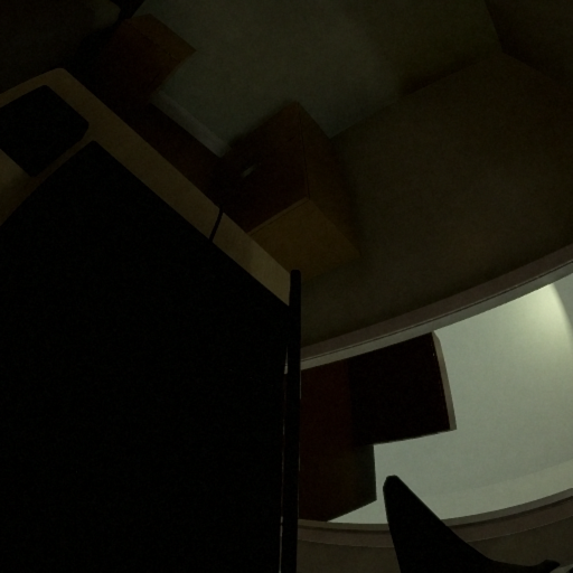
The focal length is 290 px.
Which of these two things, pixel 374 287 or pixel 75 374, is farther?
pixel 374 287

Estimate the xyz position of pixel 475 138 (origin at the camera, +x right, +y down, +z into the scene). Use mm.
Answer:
(1009, -794, 1180)

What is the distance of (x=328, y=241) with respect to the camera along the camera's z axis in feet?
4.132

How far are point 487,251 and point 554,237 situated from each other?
30.3cm

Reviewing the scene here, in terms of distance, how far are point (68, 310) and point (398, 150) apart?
1786 mm

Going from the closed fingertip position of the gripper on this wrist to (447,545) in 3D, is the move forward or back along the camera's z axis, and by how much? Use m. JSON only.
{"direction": "back", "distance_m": 0.044}

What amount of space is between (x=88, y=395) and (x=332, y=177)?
1543mm

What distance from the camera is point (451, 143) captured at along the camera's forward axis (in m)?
1.274

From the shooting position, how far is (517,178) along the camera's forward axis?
0.949 metres

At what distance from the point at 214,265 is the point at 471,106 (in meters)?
1.857

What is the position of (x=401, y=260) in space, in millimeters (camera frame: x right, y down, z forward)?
(510, -117, 1218)

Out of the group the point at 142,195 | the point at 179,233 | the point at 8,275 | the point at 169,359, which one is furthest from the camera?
the point at 179,233

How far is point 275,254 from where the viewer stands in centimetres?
133.4

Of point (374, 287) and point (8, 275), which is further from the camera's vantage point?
point (374, 287)

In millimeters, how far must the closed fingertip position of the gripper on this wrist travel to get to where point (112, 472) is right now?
138

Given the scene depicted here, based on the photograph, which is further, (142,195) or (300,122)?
(300,122)

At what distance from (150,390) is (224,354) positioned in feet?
0.349

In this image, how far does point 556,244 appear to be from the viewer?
29.56 inches

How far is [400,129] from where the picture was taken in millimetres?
1590

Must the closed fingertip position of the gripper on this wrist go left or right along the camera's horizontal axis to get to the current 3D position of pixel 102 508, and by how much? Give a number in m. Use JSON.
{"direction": "left", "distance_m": 0.124}

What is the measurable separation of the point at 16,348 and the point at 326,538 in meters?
1.214

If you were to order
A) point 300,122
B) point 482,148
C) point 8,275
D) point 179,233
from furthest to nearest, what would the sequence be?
point 300,122
point 482,148
point 179,233
point 8,275

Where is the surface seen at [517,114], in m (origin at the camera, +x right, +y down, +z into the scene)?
(1.267, -0.942, 1.028)

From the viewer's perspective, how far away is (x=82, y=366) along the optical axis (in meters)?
0.165

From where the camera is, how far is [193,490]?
190mm

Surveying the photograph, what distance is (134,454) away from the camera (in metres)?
0.168

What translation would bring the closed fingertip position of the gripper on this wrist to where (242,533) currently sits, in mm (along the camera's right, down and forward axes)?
(-41, 149, 102)
